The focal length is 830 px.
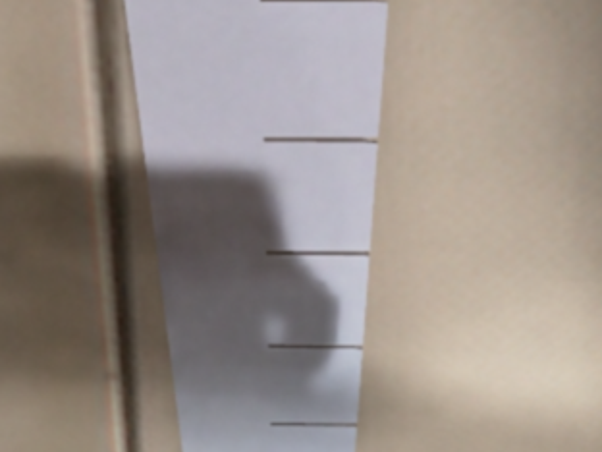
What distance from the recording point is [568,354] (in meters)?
0.150

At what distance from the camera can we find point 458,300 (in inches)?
5.57

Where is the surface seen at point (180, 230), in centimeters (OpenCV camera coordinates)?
(-1.9, 0.1, 12.7)

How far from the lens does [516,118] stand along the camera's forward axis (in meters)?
0.121

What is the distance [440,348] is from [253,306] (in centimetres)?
3.6

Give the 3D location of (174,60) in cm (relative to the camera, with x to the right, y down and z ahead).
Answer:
(-1.7, -2.2, 11.1)

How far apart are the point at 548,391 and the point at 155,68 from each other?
0.095 meters

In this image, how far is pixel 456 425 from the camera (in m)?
0.161

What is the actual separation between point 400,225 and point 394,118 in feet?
0.063

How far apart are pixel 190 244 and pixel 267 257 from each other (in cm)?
1.2

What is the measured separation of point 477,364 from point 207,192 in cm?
6.1

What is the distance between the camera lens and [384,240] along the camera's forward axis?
0.133 meters

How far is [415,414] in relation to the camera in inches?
6.24

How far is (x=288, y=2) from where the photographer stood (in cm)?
10.6

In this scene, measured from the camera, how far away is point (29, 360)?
14.8cm

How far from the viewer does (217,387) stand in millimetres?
148

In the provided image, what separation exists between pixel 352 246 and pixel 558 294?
0.127 ft

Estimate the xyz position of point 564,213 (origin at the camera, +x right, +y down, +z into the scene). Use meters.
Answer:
(0.041, -0.002, 0.131)
